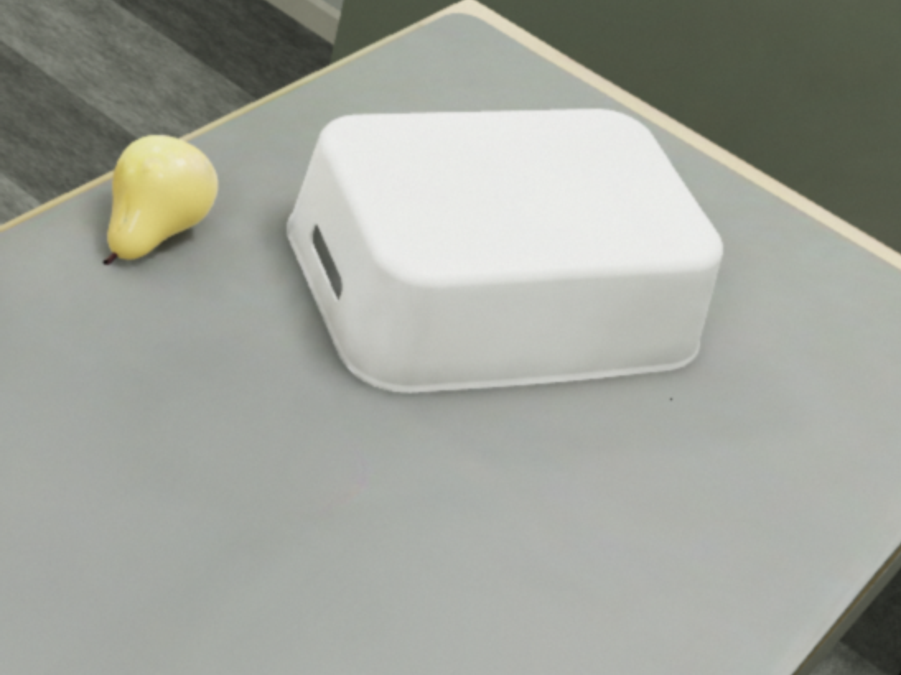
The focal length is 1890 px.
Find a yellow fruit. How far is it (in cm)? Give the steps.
Pixel: (150, 173)
Endpoints: (157, 244), (170, 137)
Apparent span = sqrt((170 - 157)^2 + (244 - 137)^2) = 108 px
True span ≈ 7.4 cm
Distance from the camera = focal length * true span / apparent span = 1890 * 7.4 / 108 = 129.5 cm
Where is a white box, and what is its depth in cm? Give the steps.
Pixel: (536, 295)
Endpoints: (296, 255), (723, 244)
Apparent span = sqrt((723 - 296)^2 + (255 - 244)^2) = 427 px
True span ≈ 29.8 cm
Distance from the camera = focal length * true span / apparent span = 1890 * 29.8 / 427 = 131.9 cm
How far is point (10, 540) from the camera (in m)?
1.086
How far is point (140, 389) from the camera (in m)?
1.205
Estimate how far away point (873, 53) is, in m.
1.851
